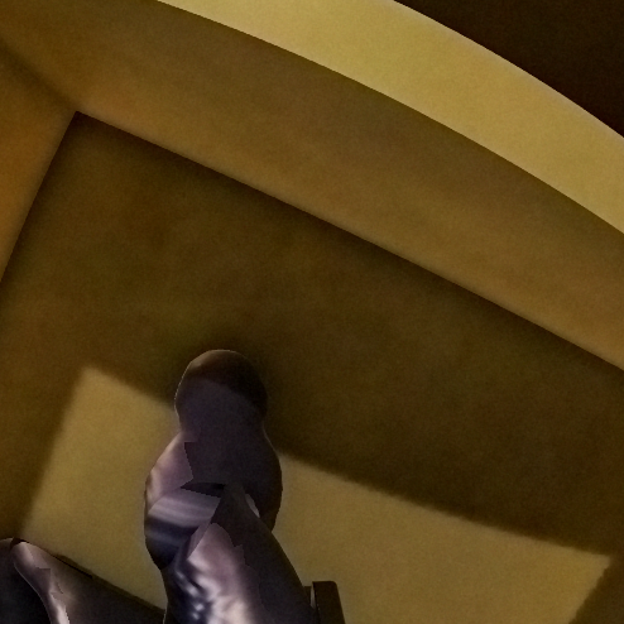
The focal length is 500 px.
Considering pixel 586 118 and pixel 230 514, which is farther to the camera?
pixel 230 514

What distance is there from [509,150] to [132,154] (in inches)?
5.02

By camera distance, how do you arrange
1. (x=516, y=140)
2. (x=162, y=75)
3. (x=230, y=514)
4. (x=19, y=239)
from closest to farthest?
(x=516, y=140)
(x=162, y=75)
(x=230, y=514)
(x=19, y=239)

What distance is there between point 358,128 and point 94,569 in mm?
174

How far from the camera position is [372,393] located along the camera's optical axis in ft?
0.53

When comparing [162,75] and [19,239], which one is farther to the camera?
[19,239]

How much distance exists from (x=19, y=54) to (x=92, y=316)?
84 millimetres

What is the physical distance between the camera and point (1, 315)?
5.71 inches

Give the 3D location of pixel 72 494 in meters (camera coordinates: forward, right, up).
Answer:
(0.154, -0.080, -0.065)

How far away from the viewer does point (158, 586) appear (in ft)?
0.53

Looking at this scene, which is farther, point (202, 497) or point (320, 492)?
point (320, 492)

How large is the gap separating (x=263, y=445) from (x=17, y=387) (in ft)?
0.29

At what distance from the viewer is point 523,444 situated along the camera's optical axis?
17.0cm

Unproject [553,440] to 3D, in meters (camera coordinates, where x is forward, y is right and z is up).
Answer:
(0.172, 0.091, -0.049)

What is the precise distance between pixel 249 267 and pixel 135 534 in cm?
10.1

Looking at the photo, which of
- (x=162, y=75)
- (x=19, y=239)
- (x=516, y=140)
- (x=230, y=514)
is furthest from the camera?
(x=19, y=239)

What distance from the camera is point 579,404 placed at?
0.17m

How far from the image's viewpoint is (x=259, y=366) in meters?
0.16

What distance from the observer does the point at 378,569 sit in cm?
16.9

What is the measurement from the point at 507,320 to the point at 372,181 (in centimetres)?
10.2

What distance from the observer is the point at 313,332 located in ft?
0.52

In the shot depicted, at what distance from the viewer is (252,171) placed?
0.12 metres

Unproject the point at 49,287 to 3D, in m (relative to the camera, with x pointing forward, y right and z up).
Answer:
(0.146, -0.083, 0.006)
